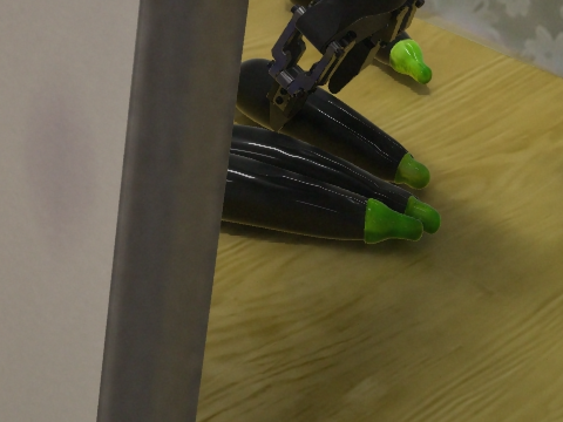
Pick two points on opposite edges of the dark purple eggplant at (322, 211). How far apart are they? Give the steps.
Real span ≈ 3.4 cm
Opposite edges: (318, 236), (328, 182)
Span in the image = √((328 - 318)² + (236 - 182)²) = 55 px
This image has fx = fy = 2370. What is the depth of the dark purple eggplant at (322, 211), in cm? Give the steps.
Depth = focal length · real span / span in the image = 2370 · 3.4 / 55 = 146.5 cm
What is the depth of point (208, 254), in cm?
54.2
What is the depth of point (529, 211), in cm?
153.9
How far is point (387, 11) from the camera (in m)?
1.456
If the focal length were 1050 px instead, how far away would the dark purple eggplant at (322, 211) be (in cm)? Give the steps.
Depth = focal length · real span / span in the image = 1050 · 3.4 / 55 = 64.9 cm
